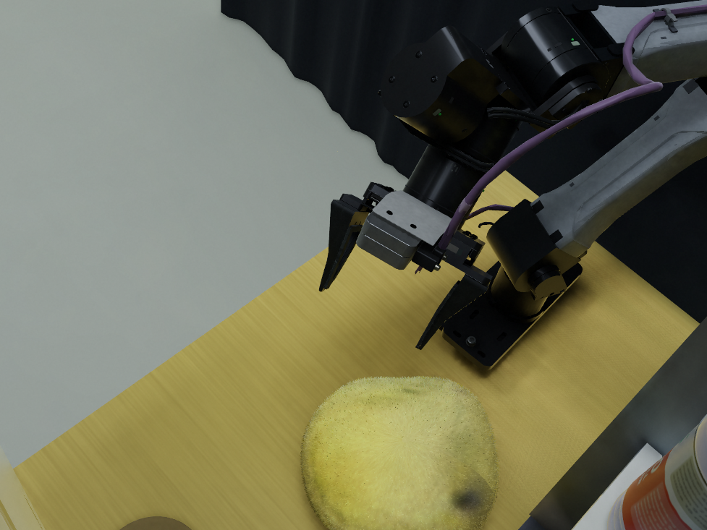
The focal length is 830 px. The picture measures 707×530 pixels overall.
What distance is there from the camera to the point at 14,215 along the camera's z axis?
74.81 inches

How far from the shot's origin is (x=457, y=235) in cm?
64.4

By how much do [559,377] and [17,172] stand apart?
1.495 metres

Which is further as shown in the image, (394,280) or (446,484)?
(394,280)

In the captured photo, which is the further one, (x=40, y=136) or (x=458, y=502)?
(x=40, y=136)

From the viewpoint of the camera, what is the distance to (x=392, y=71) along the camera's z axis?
0.606 m

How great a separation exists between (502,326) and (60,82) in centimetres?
162.5

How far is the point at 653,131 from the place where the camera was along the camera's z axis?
791 millimetres

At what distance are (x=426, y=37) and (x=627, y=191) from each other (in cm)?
106.4

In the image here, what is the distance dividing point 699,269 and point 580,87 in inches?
38.62

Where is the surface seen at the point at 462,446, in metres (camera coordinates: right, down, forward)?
(0.101, 0.168, 0.770)

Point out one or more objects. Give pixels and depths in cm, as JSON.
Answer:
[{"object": "pale yellow fluffy plush", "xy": [417, 500], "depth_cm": 73.5}]

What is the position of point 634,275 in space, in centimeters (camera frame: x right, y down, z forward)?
(35.5, 1.4, 105.2)

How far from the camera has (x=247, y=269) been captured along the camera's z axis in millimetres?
1892

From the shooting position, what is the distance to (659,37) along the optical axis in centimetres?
63.9

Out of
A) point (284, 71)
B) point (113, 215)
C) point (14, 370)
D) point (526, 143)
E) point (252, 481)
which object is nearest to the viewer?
point (526, 143)

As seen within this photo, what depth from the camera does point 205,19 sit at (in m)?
2.371

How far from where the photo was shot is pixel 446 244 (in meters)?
0.596
